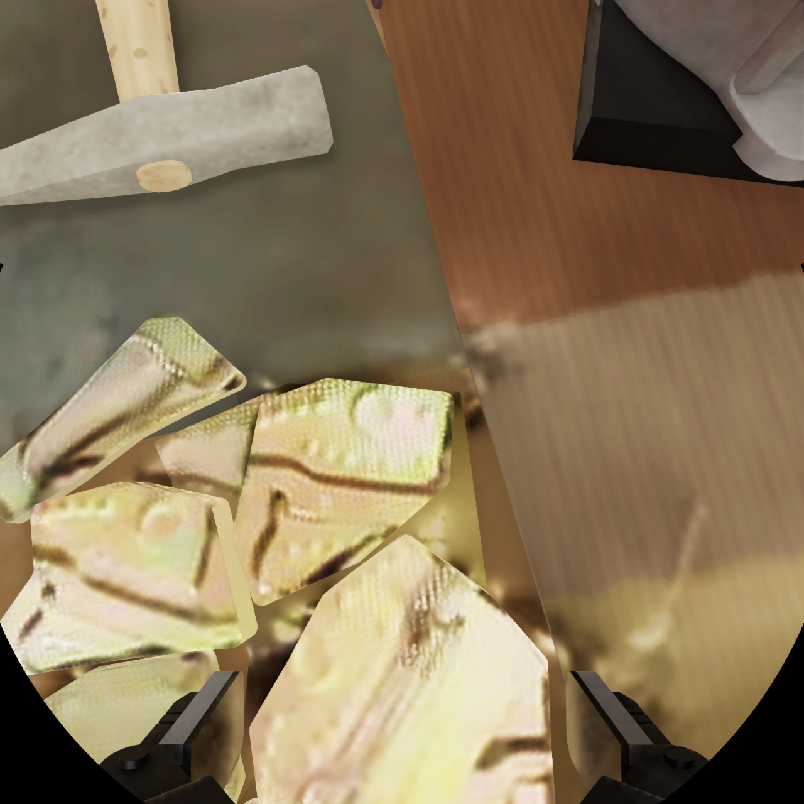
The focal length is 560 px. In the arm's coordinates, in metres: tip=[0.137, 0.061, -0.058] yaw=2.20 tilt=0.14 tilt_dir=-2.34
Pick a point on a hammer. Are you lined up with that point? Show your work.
Hammer: at (145, 154)
Going straight down, the gripper lands at: (405, 689)
Error right in the image ≈ -0.080 m
Error up in the image ≈ 0.160 m
Image right, in the arm's axes = (cos(yaw), sin(yaw)) = (cos(2.20), sin(2.20)) = (-0.589, 0.808)
Image up, in the arm's axes = (-sin(yaw), cos(yaw)) = (-0.808, -0.589)
Move = error right × image right + error up × image up = -0.080 × (-0.589, 0.808) + 0.160 × (-0.808, -0.589) = (-0.082, -0.159) m
Target = tip + move = (0.137, 0.061) + (-0.082, -0.159) = (0.055, -0.098) m
Distance to move = √((-0.082)² + (-0.159)²) = 0.179 m
Lined up (within 0.02 m)? 0.179 ≥ 0.02, so no
